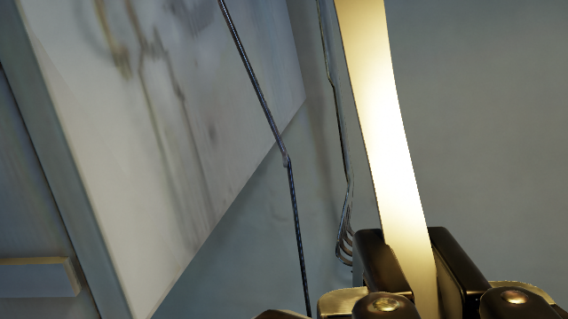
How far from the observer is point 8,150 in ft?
1.004

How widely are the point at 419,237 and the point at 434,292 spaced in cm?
1.4

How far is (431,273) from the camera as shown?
150 millimetres

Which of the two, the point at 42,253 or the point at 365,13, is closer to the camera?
the point at 365,13

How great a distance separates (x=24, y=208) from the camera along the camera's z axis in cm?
31.9

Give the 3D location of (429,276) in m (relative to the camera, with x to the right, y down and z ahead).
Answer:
(0.032, 0.026, 0.149)

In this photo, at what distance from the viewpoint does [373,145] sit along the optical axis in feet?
0.557

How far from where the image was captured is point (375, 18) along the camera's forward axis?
19.4 centimetres

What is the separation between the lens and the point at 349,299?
0.137 meters

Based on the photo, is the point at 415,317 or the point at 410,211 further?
the point at 410,211

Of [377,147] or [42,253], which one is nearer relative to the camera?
[377,147]

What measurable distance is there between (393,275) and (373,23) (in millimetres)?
83

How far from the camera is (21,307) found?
0.350 metres

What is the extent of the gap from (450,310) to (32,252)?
0.248 m

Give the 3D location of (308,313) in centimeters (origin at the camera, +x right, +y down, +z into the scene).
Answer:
(1.2, 7.6, 33.1)

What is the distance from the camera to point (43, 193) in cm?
31.2
